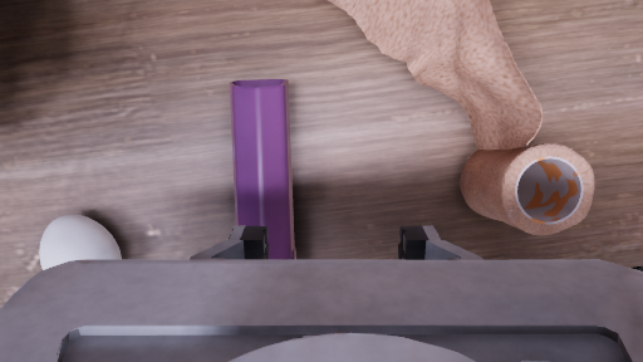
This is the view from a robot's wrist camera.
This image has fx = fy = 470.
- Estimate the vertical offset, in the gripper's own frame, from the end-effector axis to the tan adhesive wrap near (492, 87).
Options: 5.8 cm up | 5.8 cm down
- 5.8 cm up
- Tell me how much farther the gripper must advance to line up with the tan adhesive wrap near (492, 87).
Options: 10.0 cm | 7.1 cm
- 7.1 cm
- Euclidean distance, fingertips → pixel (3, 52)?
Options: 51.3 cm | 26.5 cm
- 26.5 cm
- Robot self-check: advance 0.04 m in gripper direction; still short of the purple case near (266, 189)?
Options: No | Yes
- Yes
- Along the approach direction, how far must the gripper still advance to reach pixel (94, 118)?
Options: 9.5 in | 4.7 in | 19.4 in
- 4.7 in
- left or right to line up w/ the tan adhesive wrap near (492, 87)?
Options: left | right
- right
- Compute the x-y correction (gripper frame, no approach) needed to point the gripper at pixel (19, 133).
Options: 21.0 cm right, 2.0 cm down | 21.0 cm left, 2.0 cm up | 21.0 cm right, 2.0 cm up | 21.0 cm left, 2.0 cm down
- 21.0 cm left, 2.0 cm up
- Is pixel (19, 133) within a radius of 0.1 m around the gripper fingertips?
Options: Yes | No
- No
